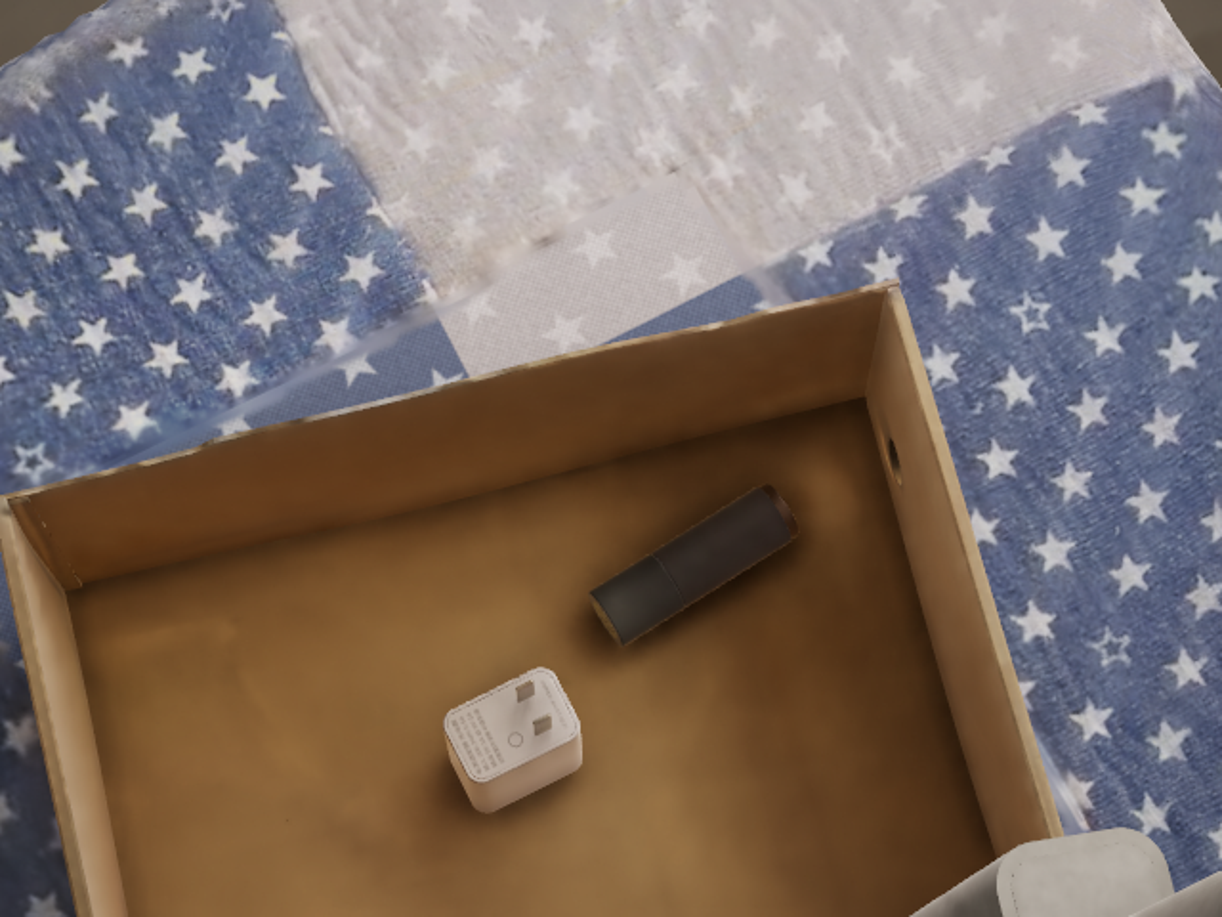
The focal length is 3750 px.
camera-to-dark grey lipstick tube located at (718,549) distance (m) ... 1.3
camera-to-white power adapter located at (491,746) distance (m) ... 1.2
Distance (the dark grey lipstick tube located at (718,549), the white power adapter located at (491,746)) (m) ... 0.1
